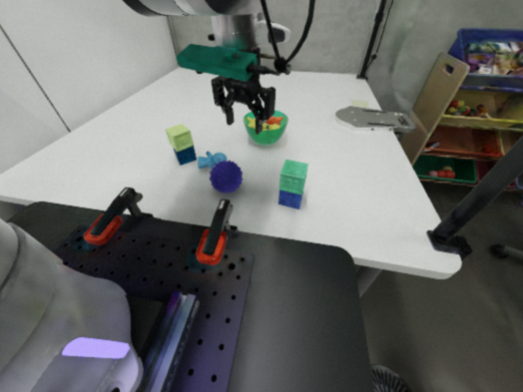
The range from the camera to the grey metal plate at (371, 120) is 83.1 cm.
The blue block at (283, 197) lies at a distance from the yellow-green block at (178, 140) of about 34.0 cm.
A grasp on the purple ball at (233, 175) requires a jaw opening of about 8.0 cm.
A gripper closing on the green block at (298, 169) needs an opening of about 5.4 cm.
